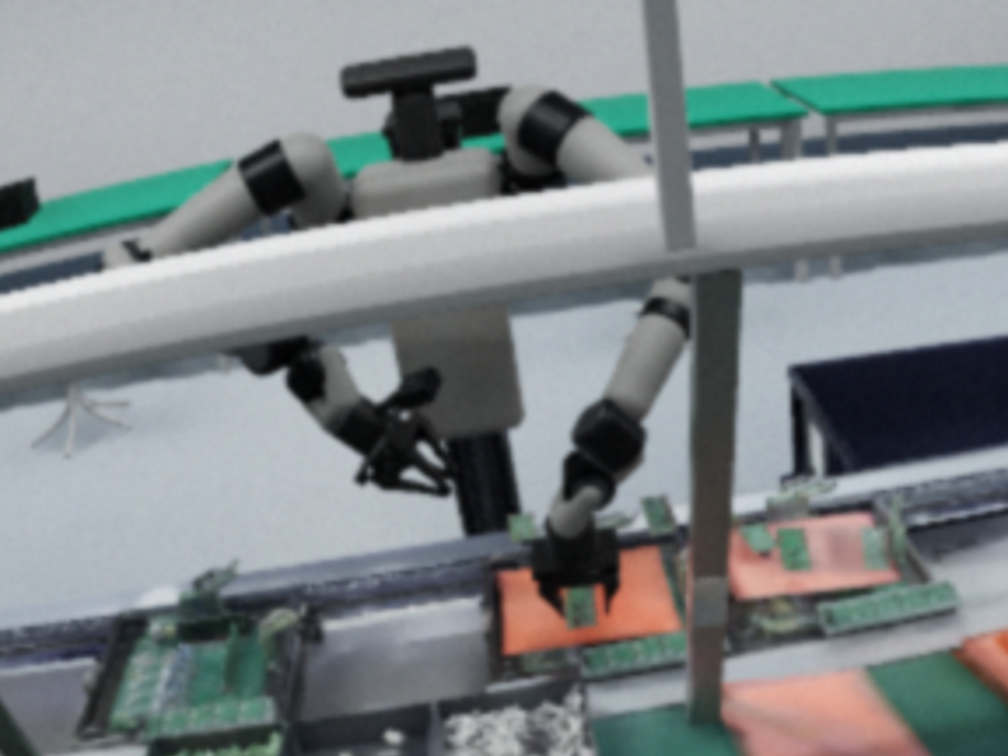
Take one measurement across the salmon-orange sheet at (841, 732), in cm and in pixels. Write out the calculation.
Real span ≈ 17.6 cm
Opposite edges: (735, 750), (905, 722)
Span in pixels = √((905 - 735)² + (750 - 722)²) = 172 px
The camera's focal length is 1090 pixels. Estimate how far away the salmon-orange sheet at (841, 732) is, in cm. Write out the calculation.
Depth = focal length · real span / span in pixels = 1090 · 17.6 / 172 = 111.5 cm
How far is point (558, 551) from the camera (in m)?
1.211
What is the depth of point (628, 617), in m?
1.299
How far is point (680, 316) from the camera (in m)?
1.199
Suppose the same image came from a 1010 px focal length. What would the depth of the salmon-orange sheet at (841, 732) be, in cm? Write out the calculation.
Depth = focal length · real span / span in pixels = 1010 · 17.6 / 172 = 103.3 cm
